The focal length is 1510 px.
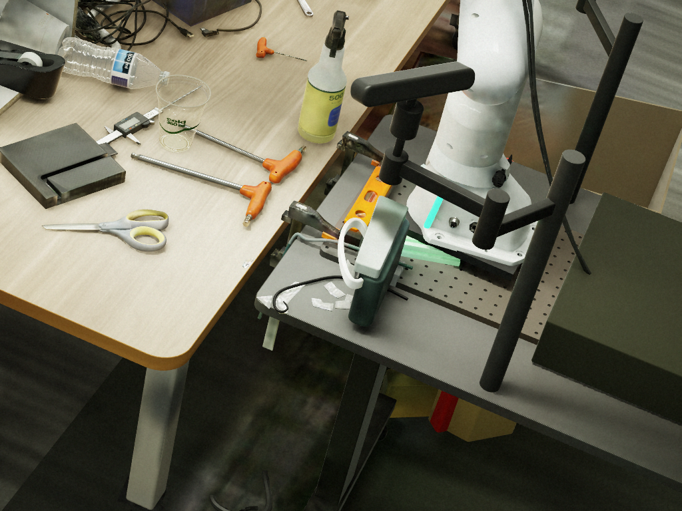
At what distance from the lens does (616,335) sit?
2.265 meters

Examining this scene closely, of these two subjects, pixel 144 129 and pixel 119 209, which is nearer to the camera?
pixel 119 209

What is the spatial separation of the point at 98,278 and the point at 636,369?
827mm

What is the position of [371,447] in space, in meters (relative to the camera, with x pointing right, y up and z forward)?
(0.062, -0.384, 3.012)

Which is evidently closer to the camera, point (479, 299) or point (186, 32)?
point (479, 299)

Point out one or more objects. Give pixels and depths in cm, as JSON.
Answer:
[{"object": "black tape dispenser", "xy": [23, 78], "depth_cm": 258.3}, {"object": "water bottle", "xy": [113, 62], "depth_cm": 266.2}, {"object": "black square block", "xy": [71, 158], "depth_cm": 248.4}, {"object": "yellow label spray bottle", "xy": [316, 103], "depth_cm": 263.7}, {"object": "clear plastic cup", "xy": [178, 121], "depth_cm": 253.3}]

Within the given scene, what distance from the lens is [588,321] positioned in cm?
227.8

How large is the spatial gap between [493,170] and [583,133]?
270mm

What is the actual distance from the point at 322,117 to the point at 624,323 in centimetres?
68.3

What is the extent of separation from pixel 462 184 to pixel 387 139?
0.351 metres

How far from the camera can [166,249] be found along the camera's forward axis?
94.32 inches

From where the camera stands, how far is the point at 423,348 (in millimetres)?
2294

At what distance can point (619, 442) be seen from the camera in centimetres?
222.5

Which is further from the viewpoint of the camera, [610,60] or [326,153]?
[326,153]

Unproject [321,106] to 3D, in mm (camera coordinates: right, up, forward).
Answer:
(-34, 261, 2638)

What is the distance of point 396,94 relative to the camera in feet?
6.156

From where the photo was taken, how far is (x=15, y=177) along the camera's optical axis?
2.452m

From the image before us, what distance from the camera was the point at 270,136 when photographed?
268.3 centimetres
